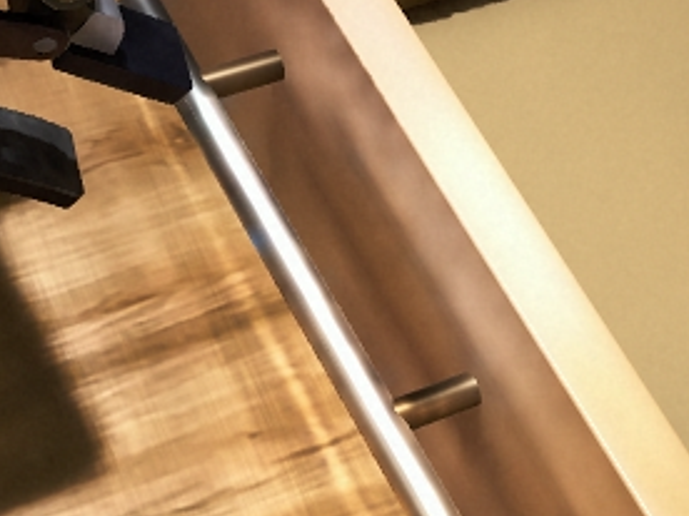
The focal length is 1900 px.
how far away is the surface at (290, 203) from the camera in this shot -> 591 millimeters
When you look at this picture and think about how far things are from the camera, which would you say is nearer, the surface at (283, 497) or the surface at (33, 175)? -> the surface at (33, 175)
How far away does the surface at (56, 462) sit from the point where this was shot? -> 1367 millimeters
Please tell me the depth of the surface at (81, 514) as seen from the camera. -> 1345 millimeters
Report the depth value at the surface at (393, 265). -> 529 millimeters
